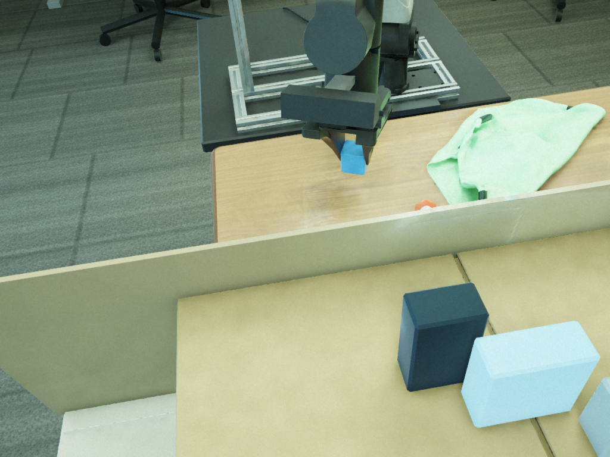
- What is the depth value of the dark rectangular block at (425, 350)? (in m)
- The dark rectangular block at (425, 350) has a depth from the camera of 0.37 meters.
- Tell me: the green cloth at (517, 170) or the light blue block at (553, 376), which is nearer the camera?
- Of the green cloth at (517, 170) and the light blue block at (553, 376), the camera is closer to the light blue block.
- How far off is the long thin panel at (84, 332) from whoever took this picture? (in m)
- The image puts the long thin panel at (84, 332) at a depth of 0.50 meters.
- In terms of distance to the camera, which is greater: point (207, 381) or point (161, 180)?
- Of point (207, 381) and point (161, 180), the one sitting further away is point (161, 180).
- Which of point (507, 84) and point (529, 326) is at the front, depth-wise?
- Between point (507, 84) and point (529, 326), the lens is nearest to point (529, 326).
